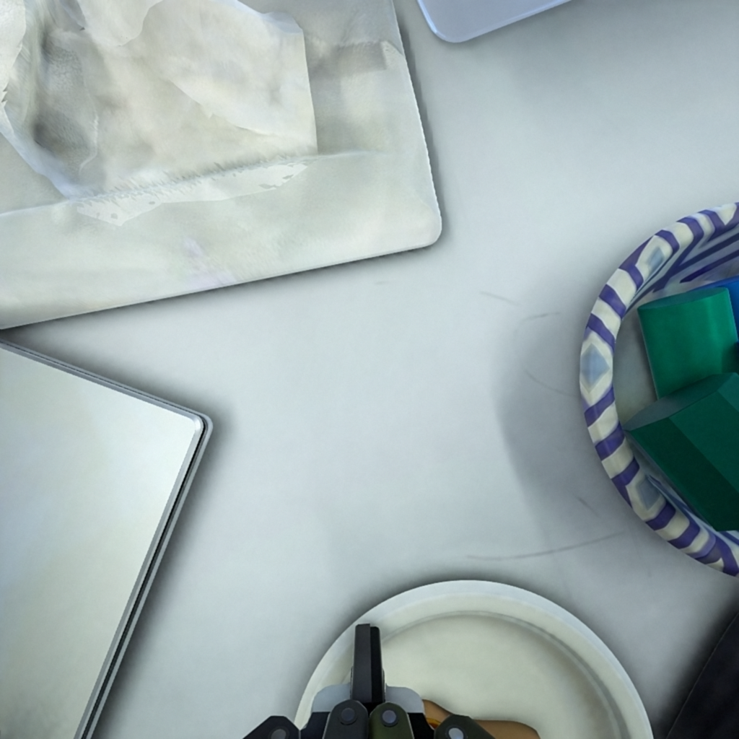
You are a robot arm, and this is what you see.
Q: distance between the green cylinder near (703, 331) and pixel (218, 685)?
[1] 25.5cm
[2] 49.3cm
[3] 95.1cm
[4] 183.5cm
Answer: [1] 25.5cm
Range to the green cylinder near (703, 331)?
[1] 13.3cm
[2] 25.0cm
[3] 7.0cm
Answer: [1] 13.3cm
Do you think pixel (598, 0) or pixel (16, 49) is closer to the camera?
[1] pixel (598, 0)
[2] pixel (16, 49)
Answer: [2] pixel (16, 49)
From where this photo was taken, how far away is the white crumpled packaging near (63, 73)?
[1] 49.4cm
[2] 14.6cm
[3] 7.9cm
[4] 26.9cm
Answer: [2] 14.6cm
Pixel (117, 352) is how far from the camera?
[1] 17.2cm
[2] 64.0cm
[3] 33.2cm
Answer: [1] 17.2cm
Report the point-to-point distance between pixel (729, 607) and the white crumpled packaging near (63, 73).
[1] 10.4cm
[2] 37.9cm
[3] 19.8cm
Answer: [2] 37.9cm
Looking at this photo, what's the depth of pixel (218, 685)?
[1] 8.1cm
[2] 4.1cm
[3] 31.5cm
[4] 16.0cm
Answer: [4] 16.0cm
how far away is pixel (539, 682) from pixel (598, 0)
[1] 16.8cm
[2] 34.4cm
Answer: [2] 34.4cm
